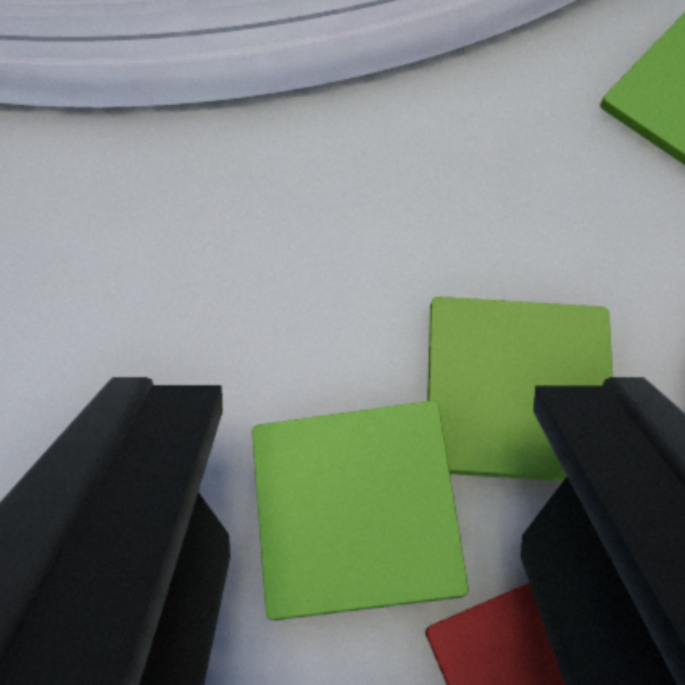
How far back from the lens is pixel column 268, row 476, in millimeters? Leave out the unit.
115
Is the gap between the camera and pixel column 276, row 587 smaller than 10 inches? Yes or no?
yes
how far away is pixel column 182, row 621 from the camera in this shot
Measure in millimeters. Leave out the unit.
77
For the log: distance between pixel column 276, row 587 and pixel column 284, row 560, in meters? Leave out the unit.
0.004
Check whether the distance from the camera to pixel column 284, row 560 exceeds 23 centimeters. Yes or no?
no
